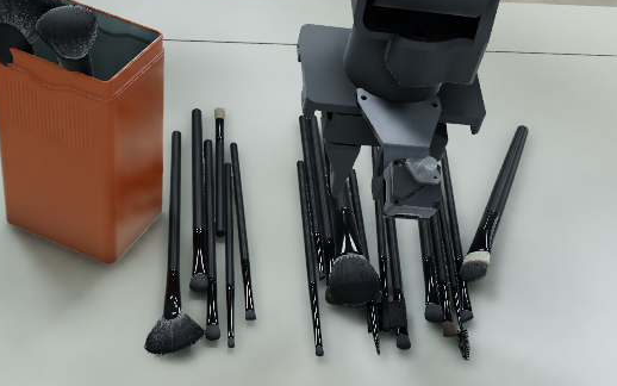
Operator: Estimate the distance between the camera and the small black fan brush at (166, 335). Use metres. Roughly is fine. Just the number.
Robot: 0.75
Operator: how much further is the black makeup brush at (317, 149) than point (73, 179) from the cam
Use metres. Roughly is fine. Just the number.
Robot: 0.13
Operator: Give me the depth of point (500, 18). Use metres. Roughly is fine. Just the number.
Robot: 1.07
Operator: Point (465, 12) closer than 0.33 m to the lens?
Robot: No
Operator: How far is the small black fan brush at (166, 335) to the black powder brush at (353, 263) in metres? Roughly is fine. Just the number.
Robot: 0.13
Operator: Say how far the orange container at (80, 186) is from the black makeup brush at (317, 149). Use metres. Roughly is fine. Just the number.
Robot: 0.19
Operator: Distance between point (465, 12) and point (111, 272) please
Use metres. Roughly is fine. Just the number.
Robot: 0.29
